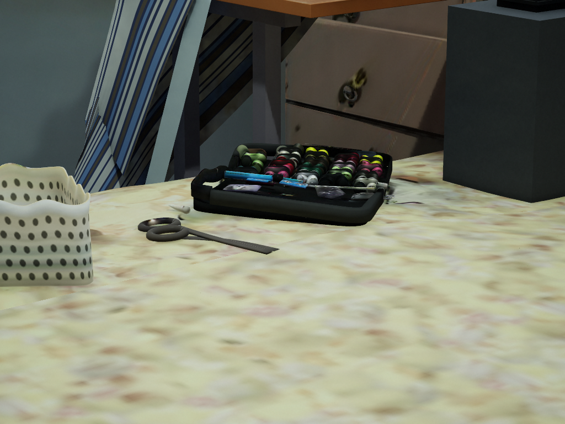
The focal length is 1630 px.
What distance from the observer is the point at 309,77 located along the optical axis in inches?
120.55

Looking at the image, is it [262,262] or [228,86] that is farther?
[228,86]

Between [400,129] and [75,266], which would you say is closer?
[75,266]

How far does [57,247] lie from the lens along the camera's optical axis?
4.611 feet

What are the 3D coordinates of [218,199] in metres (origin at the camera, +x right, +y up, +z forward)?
(-0.064, 0.013, 1.651)

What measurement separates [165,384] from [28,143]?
1697 mm

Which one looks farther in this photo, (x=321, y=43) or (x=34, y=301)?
(x=321, y=43)

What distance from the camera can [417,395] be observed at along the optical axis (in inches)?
47.03

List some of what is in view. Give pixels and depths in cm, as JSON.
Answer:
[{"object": "dark grey scissors", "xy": [153, 236], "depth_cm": 156.6}, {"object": "black open sewing kit", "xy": [344, 188], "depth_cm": 176.7}]

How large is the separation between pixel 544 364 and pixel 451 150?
688 mm

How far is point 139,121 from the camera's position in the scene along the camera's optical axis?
7.147 feet

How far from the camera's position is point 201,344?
1.295 meters

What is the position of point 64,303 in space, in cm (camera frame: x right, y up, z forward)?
(-18.6, -7.8, 139.2)

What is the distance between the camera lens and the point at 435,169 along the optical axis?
201.2cm

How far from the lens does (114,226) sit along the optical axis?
162.0 cm

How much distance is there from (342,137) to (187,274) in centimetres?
158.2

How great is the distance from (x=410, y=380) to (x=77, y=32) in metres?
1.769

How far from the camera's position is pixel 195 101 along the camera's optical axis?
2166mm
